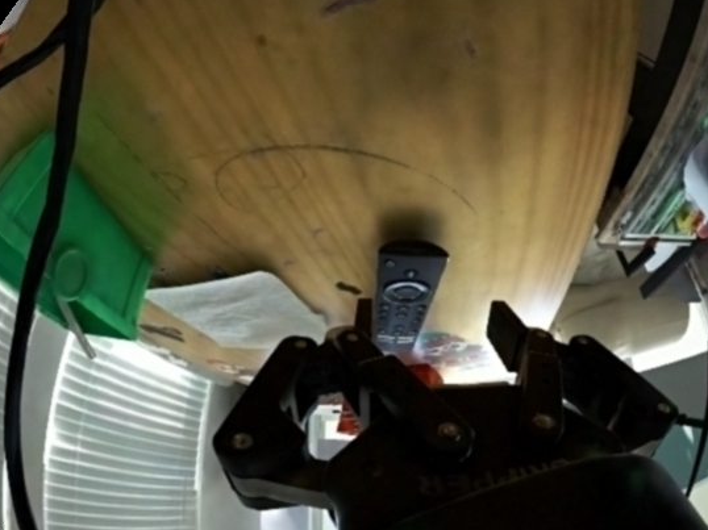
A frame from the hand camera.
lateral correction for the white kitchen paper at pixel (x=220, y=311) = left
gripper-frame offset to point (x=141, y=233) = left 0.184 m, up 0.046 m, forward 0.016 m
Euclidean distance to the black remote control at pixel (x=396, y=296) from fingertips = 0.034 m
point (x=538, y=249) alignment move from the gripper's centerline = right 0.072 m, up 0.030 m
jaw tip to point (x=224, y=361) distance = 0.368 m
fingertip plane to the white kitchen paper at pixel (x=220, y=311) = 0.081 m
